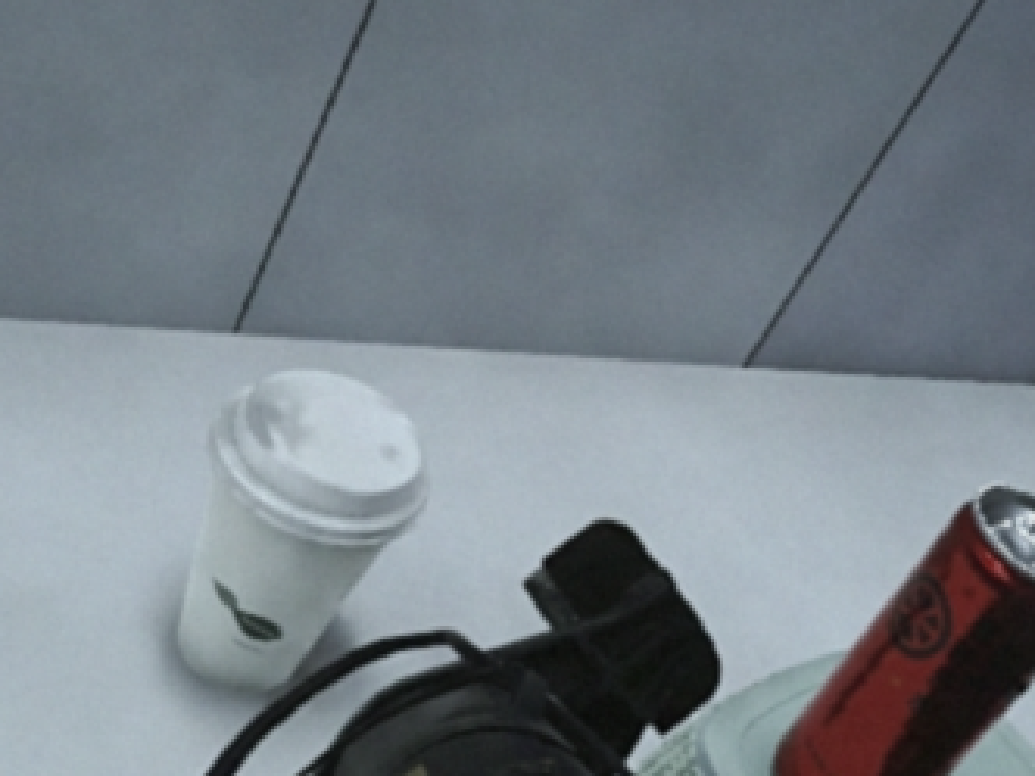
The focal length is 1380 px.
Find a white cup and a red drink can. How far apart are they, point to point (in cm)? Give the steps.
White cup: at (291, 506), depth ≈ 52.5 cm
Red drink can: at (871, 755), depth ≈ 50.4 cm
Offset in the image plane ≈ 23.3 cm
Depth offset = 52.5 − 50.4 = 2.1 cm
Distance = √(offset in the image plane² + depth offset²) = √(23.3² + 2.1²) = 23.4 cm
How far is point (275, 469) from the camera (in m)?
0.525
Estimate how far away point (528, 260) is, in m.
0.867
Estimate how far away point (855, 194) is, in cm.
97.6
